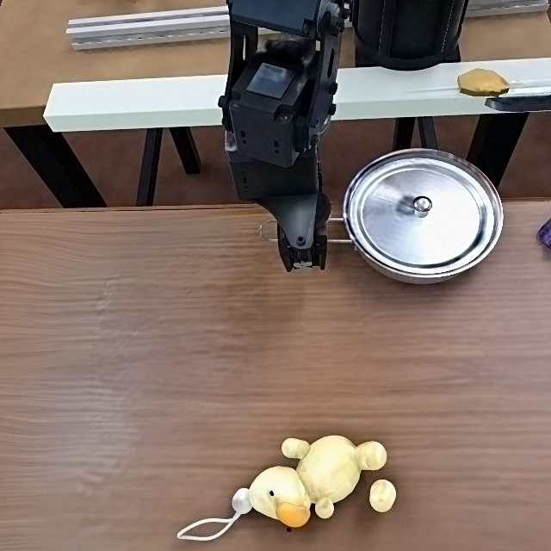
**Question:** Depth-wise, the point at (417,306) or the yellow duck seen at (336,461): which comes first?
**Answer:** yellow duck seen at (336,461)

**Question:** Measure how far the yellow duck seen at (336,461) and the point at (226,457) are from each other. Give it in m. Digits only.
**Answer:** 0.074

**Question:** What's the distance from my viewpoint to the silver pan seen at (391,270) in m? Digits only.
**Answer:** 0.352

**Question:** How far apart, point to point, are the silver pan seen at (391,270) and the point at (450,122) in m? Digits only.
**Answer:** 1.089

